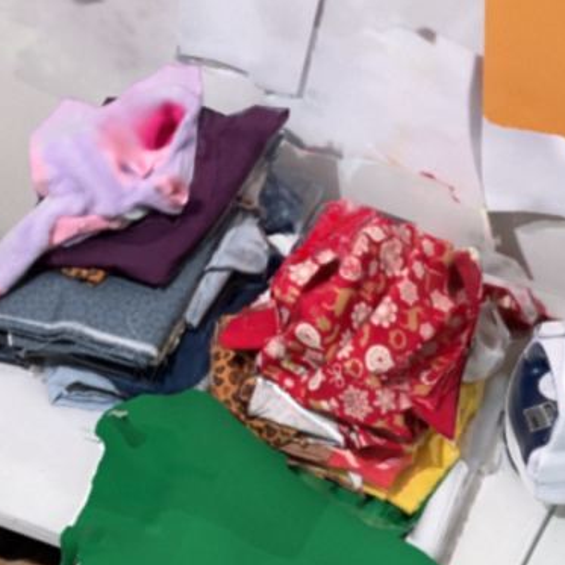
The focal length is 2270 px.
The distance between the lens and the lilac garment at (x=152, y=120) is 8 ft.
Measured in 3D, the distance from the lilac garment at (x=152, y=120) to the red floral print cloth at (x=350, y=356) is 1 ft.
The scene depth at the red floral print cloth at (x=350, y=356) is 7 ft.
The distance from the camera to the point at (x=553, y=74) is 8 ft.
The range from the camera to the point at (x=190, y=473) is 7 ft.
Going straight from the point at (x=190, y=473) to the point at (x=550, y=88) covers 2 ft.
